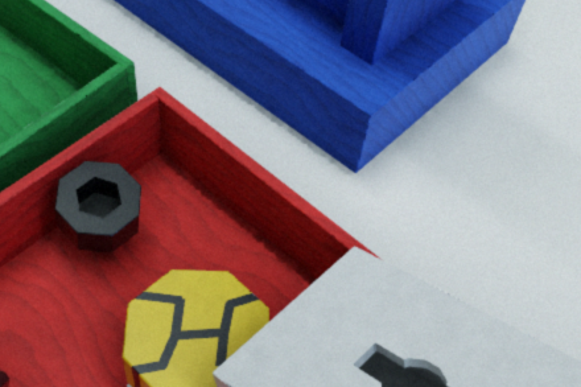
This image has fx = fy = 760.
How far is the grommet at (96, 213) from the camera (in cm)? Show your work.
Physical size ≈ 2.7 cm
Opposite edges: (93, 250), (101, 162)
Size in the image = √((101 - 93)² + (250 - 162)²) = 88 px
Depth = focal length × physical size / size in the image = 760 × 2.7 / 88 = 23.3 cm
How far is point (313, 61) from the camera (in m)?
0.257
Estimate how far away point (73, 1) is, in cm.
32.2
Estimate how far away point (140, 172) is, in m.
0.262
